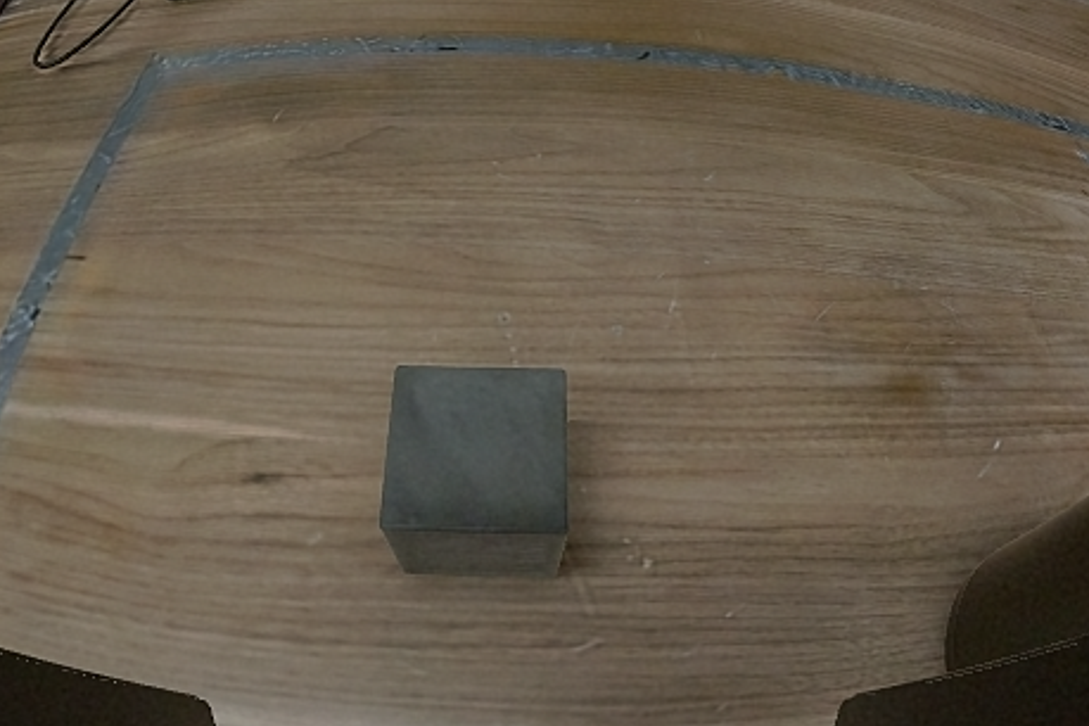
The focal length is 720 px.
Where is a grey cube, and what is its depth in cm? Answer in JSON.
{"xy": [463, 447], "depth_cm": 20.1}
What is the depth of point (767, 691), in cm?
21.3
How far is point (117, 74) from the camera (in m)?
0.38
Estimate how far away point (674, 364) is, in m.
0.28
